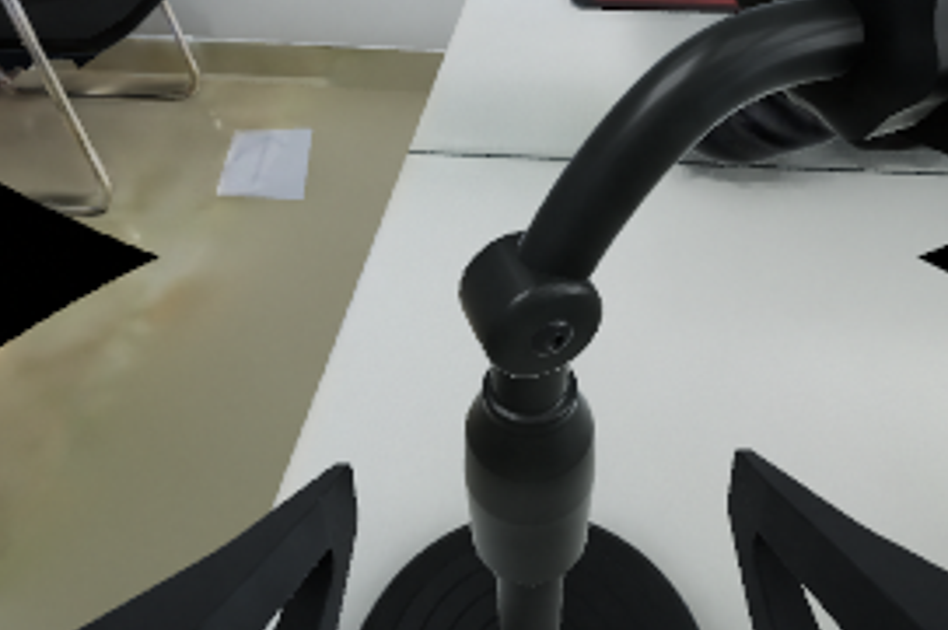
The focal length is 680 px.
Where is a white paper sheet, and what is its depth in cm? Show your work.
Location: (260, 162)
Edge pixels: (223, 164), (306, 164)
Apparent size = 306 - 223 = 83 px
Physical size ≈ 21.4 cm
Distance from the camera = focal length × physical size / apparent size = 680 × 21.4 / 83 = 175.3 cm
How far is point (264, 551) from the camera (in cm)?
8.8
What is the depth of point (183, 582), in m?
0.080
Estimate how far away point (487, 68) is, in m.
0.538
